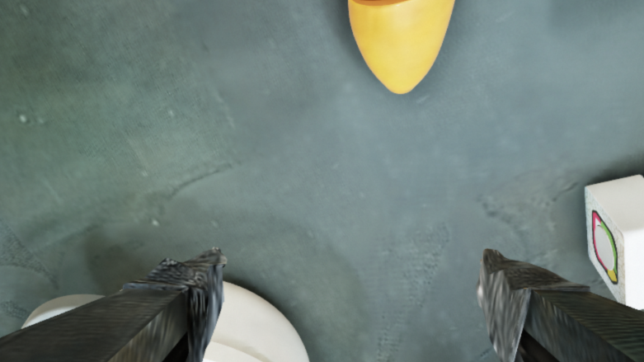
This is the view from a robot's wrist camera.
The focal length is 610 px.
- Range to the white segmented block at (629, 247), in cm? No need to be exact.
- around 21 centimeters
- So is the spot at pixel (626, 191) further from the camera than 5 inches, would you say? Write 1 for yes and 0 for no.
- 1
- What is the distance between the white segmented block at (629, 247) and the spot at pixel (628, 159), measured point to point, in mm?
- around 42 millimeters
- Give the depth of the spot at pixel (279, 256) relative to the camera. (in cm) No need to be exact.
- around 26 centimeters
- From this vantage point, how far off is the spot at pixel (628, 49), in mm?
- around 214 millimeters
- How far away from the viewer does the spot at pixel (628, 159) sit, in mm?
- around 234 millimeters
